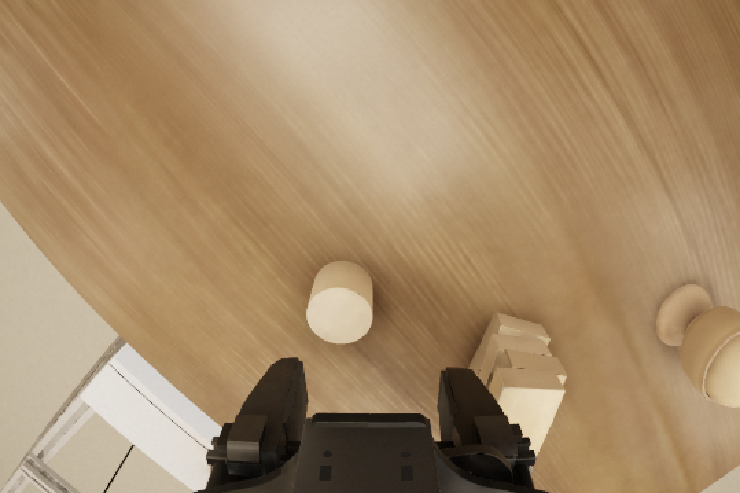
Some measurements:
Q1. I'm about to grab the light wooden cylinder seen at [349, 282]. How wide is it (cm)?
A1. 2.7 cm

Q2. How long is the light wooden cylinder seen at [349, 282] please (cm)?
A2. 4.0 cm

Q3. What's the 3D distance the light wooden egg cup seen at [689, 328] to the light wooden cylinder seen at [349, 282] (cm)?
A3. 17.9 cm

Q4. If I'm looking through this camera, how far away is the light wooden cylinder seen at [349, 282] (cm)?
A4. 19.5 cm

